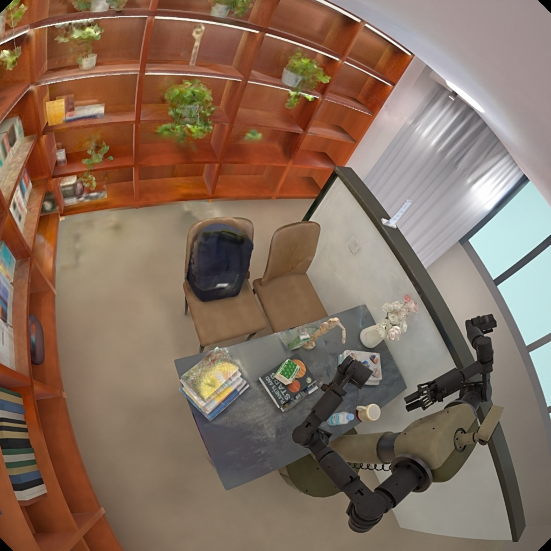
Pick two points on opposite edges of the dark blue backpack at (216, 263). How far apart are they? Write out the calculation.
True span ≈ 33.9 cm
Edges: (190, 255), (246, 273)
Span in pixels = √((246 - 190)² + (273 - 255)²) = 59 px
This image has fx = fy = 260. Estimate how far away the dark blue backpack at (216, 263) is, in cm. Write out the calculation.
Depth = focal length × true span / span in pixels = 260 × 33.9 / 59 = 149.4 cm
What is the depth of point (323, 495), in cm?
119.5
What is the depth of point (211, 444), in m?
0.899
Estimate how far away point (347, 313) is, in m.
1.509
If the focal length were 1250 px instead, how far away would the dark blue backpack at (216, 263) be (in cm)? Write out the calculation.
Depth = focal length × true span / span in pixels = 1250 × 33.9 / 59 = 718.2 cm
